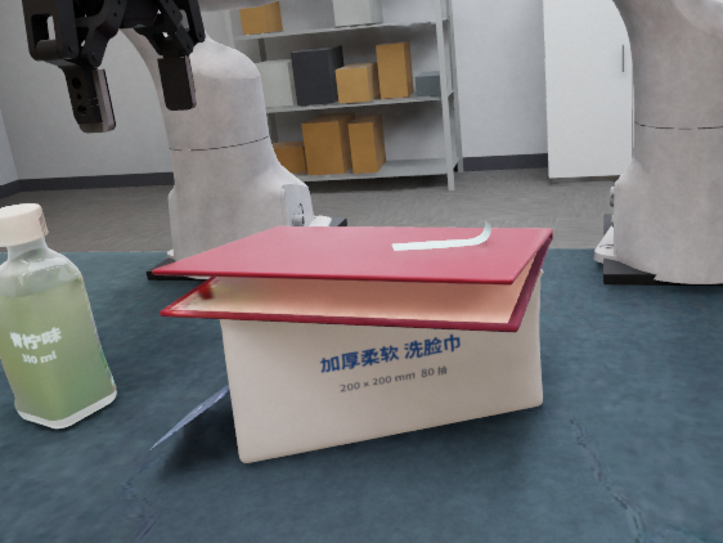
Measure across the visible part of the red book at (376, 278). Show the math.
True size ≈ 21.9 cm
Endpoints: (211, 277), (537, 280)
Size in the image = √((537 − 211)² + (280 − 277)²) = 326 px
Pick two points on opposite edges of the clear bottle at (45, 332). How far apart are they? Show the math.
True size ≈ 13.5 cm
Endpoints: (19, 244), (73, 423)
Size in the image = √((73 − 19)² + (423 − 244)²) = 187 px
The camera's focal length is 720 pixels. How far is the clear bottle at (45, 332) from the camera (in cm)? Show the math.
Distance = focal length × true size ÷ size in the image = 720 × 13.5 ÷ 187 = 52.0 cm
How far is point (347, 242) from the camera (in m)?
0.495
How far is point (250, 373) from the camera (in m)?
0.445
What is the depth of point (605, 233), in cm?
80.4
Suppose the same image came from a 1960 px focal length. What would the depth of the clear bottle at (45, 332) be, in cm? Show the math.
Distance = focal length × true size ÷ size in the image = 1960 × 13.5 ÷ 187 = 141.5 cm
